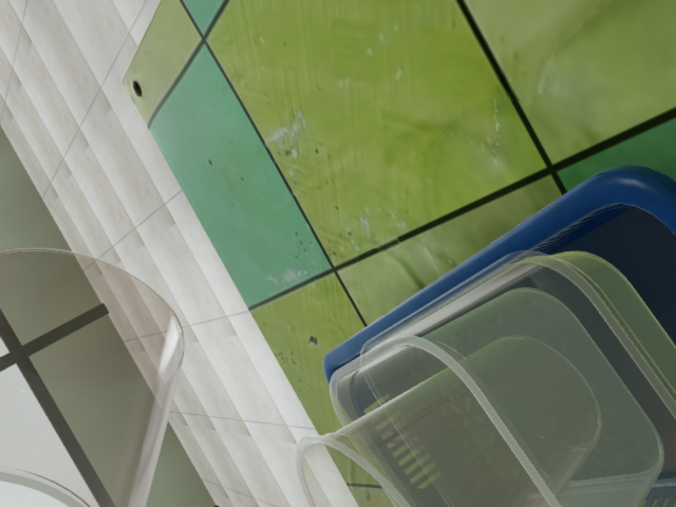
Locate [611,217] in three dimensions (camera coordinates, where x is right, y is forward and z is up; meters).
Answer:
(0.114, 0.307, 0.015)

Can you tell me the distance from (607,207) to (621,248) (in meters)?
0.051

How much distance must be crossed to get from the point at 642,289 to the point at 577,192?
3.19 inches

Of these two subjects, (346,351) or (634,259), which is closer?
(634,259)

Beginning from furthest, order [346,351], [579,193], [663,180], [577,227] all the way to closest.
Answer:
[346,351]
[577,227]
[579,193]
[663,180]

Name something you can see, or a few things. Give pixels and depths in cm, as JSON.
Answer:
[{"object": "clear square container", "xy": [601, 435], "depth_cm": 31.4}]

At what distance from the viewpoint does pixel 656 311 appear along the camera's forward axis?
320 millimetres

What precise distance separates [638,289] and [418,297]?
0.106 m

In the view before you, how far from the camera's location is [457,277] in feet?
1.128

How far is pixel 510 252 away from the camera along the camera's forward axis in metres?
0.308

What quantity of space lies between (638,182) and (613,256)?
87mm

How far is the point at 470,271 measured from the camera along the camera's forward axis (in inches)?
13.17

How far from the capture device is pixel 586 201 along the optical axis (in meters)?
0.264

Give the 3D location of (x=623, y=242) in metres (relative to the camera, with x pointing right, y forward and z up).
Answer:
(0.124, 0.317, 0.005)

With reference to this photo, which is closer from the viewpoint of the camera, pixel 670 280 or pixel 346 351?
pixel 670 280

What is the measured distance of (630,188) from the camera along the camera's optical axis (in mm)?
248

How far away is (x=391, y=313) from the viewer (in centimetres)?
40.7

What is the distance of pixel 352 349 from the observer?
0.463 m
